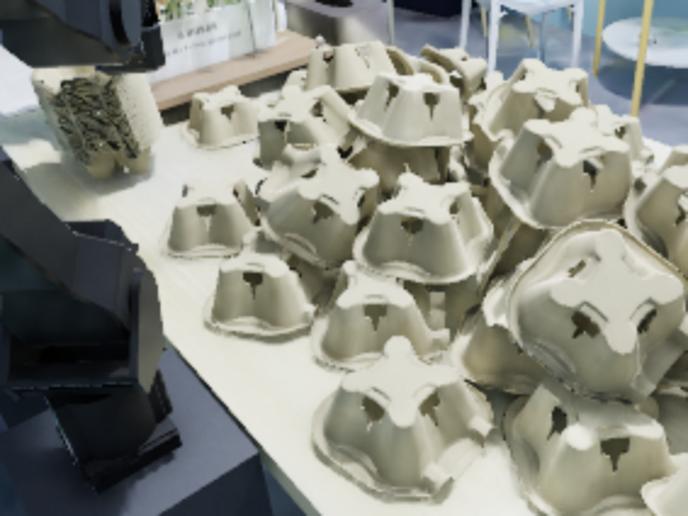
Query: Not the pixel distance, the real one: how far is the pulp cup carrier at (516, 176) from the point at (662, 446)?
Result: roughly 8.6 inches
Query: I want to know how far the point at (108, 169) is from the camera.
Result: roughly 32.1 inches
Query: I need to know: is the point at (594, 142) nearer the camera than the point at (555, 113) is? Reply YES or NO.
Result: YES
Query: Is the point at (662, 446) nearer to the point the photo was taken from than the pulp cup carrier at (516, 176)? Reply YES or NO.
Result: YES
